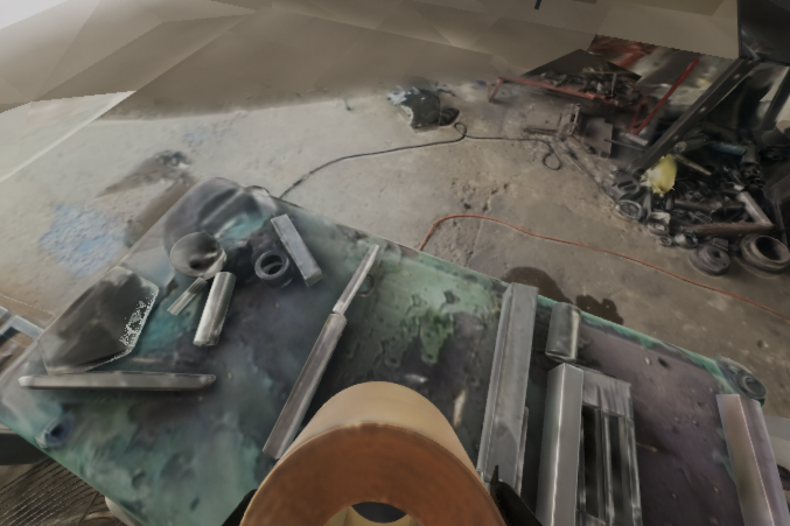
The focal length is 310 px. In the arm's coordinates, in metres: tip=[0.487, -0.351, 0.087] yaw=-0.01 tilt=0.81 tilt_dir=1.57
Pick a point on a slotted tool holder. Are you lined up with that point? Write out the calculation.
Slotted tool holder: at (617, 500)
Where the gripper would land if lowered straight down: (381, 475)
Offset right in the picture: about 0.098 m
Offset up in the picture: about -0.007 m
Picture right, in the arm's axes = (cos(yaw), sin(yaw)) = (cos(-0.01), sin(-0.01)) = (1.000, -0.010)
Picture up, in the arm's axes = (-sin(yaw), cos(yaw)) = (0.010, 1.000)
Move = offset right * picture right + offset up * picture up = 0.098 * (1.000, -0.010) + (-0.007) * (0.010, 1.000) = (0.098, -0.008) m
Target = tip + move = (0.487, -0.351) + (0.098, -0.008) = (0.585, -0.359) m
Distance to move = sqrt(0.098^2 + (-0.008)^2) = 0.098 m
Lined up (within 0.02 m)? 0.098 >= 0.02, so no
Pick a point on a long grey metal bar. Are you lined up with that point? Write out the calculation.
Long grey metal bar: at (507, 412)
Where the gripper would land if lowered straight down: (381, 475)
Offset right in the picture: about 0.056 m
Offset up in the picture: about 0.024 m
Picture right, in the arm's axes = (cos(yaw), sin(yaw)) = (cos(-0.01), sin(-0.01)) = (1.000, -0.010)
Picture up, in the arm's axes = (-sin(yaw), cos(yaw)) = (0.010, 1.000)
Move = offset right * picture right + offset up * picture up = 0.056 * (1.000, -0.010) + 0.024 * (0.010, 1.000) = (0.056, 0.023) m
Target = tip + move = (0.487, -0.351) + (0.056, 0.023) = (0.543, -0.328) m
Distance to move = sqrt(0.056^2 + 0.023^2) = 0.061 m
Lined up (within 0.02 m)? 0.061 >= 0.02, so no
